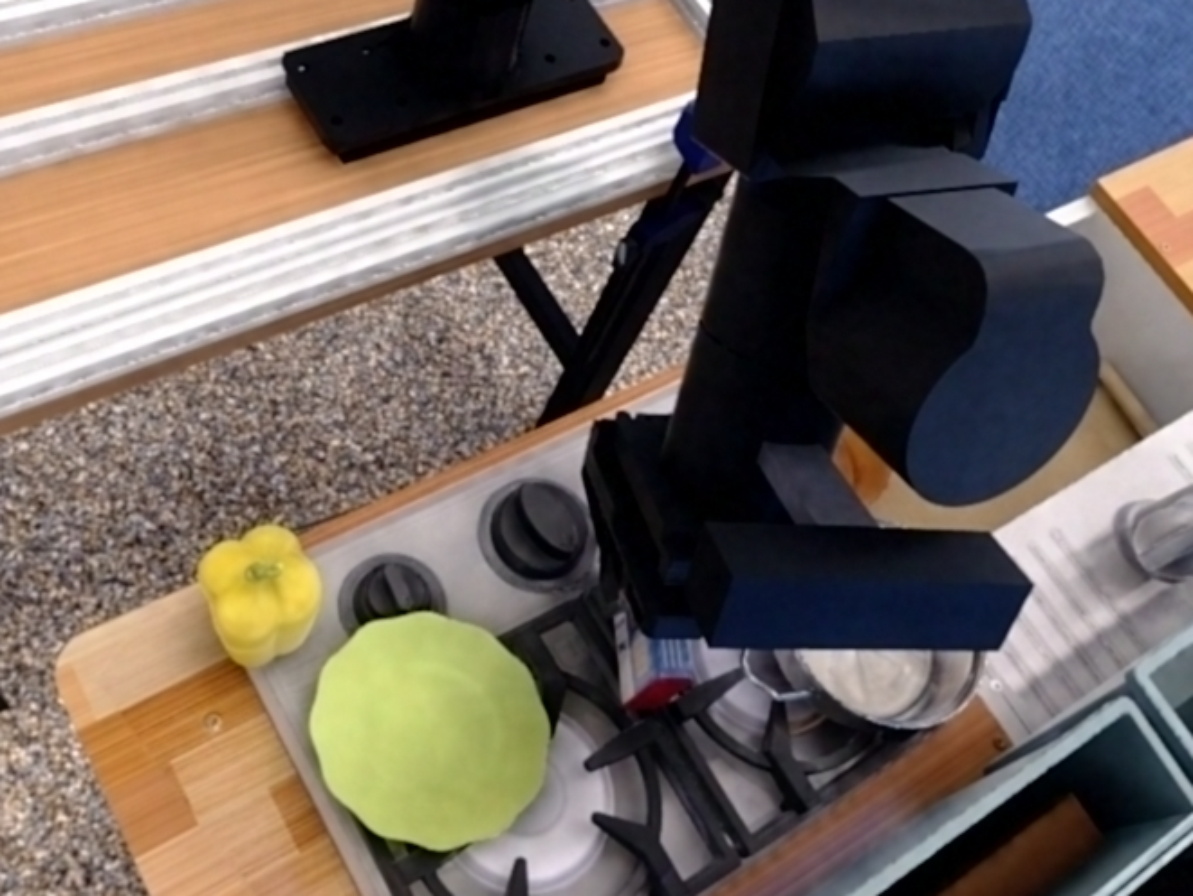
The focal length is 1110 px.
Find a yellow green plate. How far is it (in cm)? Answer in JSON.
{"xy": [457, 734], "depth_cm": 46.0}
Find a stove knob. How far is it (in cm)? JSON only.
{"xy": [535, 517], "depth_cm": 51.0}
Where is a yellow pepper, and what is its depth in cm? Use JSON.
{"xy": [284, 600], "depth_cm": 43.1}
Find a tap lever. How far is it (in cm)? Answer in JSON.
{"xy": [1192, 542], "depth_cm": 54.0}
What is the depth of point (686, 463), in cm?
37.4
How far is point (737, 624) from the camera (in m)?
0.299
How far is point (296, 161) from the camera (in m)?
0.613
